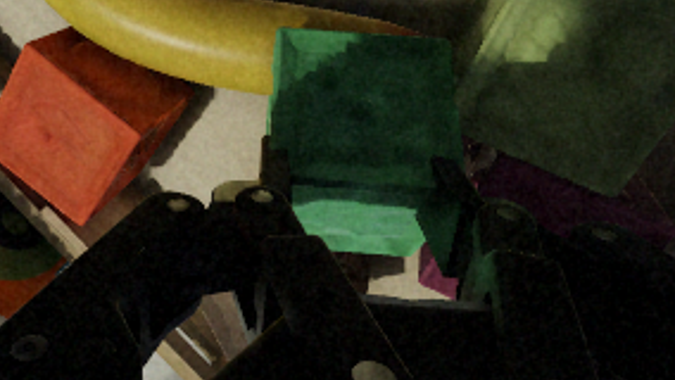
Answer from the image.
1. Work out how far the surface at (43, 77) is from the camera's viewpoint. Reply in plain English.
The surface at (43, 77) sits 189mm from the camera.
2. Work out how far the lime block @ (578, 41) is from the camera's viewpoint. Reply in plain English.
The lime block @ (578, 41) sits 163mm from the camera.
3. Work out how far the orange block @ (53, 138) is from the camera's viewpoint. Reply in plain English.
The orange block @ (53, 138) sits 201mm from the camera.
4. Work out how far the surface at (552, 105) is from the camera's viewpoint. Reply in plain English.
The surface at (552, 105) sits 170mm from the camera.
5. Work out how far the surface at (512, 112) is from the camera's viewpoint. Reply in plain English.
The surface at (512, 112) sits 173mm from the camera.
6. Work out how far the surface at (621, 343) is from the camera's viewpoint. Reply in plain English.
The surface at (621, 343) sits 139mm from the camera.
